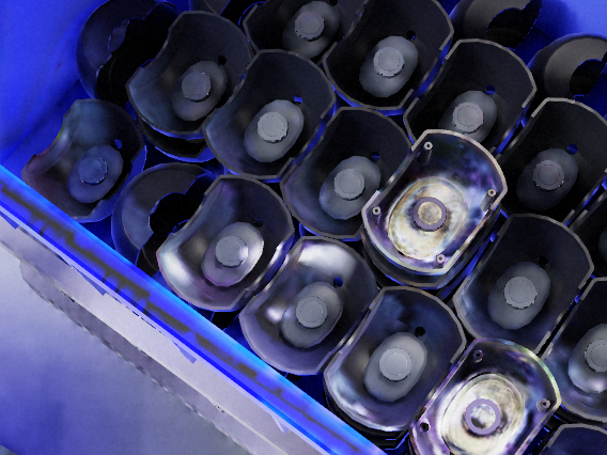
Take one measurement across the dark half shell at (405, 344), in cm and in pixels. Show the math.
True size ≈ 8.5 cm
Endpoints: (353, 419), (438, 299)
Size in the image = √((438 - 353)² + (419 - 299)²) = 147 px
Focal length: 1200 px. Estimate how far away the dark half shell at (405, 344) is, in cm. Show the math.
Distance = focal length × true size / size in the image = 1200 × 8.5 / 147 = 69.4 cm
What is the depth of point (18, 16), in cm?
74.7
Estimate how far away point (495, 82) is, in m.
0.759
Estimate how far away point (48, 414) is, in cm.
116.9
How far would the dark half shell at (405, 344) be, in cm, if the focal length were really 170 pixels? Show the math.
Distance = focal length × true size / size in the image = 170 × 8.5 / 147 = 9.8 cm
